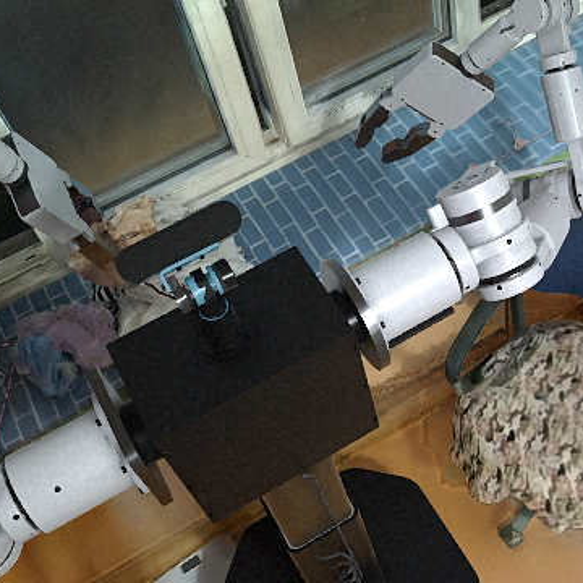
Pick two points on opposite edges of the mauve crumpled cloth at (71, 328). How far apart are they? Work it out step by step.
Real span ~ 10.5 cm
Opposite edges: (61, 349), (84, 303)
Span in pixels = sqrt((84 - 61)**2 + (349 - 303)**2) = 51 px
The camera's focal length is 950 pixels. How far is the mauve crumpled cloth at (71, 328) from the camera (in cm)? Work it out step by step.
Distance from the camera = focal length * real span / span in pixels = 950 * 10.5 / 51 = 195.6 cm
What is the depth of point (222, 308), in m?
1.150
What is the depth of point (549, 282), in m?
2.142
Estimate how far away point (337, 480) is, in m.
1.551
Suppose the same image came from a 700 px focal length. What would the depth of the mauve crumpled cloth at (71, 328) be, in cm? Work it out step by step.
Distance from the camera = focal length * real span / span in pixels = 700 * 10.5 / 51 = 144.1 cm
